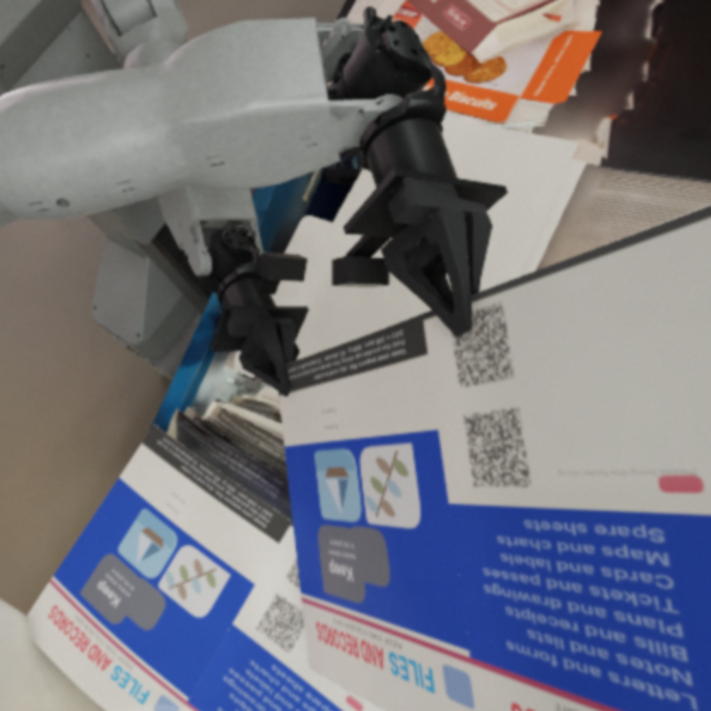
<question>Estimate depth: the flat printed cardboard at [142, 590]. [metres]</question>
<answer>0.700</answer>
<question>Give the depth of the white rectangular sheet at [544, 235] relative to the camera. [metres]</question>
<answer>0.892</answer>
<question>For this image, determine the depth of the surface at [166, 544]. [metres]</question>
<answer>0.711</answer>
